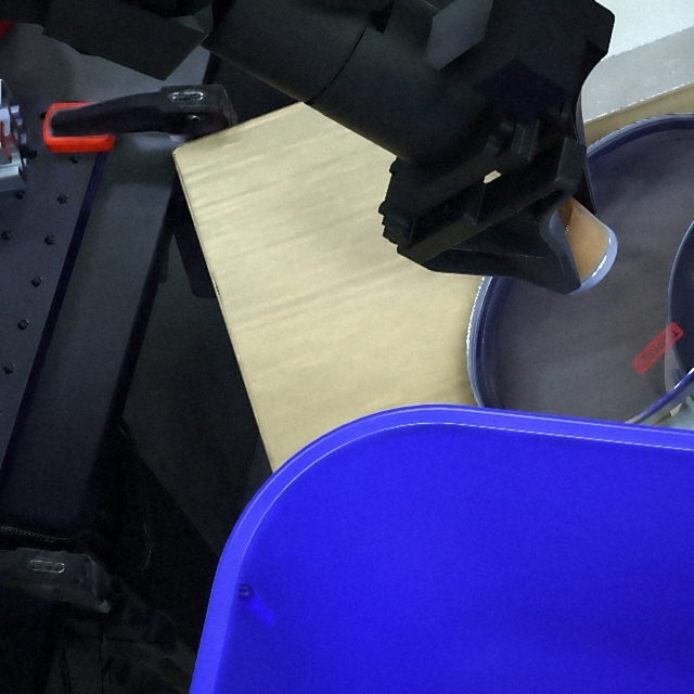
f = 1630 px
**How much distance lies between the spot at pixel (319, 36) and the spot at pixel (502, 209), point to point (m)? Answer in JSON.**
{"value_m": 0.097}

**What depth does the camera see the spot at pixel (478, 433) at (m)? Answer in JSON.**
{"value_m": 0.442}

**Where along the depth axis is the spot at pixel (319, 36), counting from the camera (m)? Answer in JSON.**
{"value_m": 0.591}

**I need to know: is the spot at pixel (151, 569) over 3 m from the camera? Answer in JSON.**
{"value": false}

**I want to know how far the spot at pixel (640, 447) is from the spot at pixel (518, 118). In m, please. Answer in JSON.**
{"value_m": 0.201}

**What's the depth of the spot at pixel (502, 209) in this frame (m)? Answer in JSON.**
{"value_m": 0.620}

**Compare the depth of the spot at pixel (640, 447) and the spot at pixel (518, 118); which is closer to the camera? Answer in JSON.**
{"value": "spot at pixel (640, 447)"}

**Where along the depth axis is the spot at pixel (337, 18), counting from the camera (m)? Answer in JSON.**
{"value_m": 0.591}

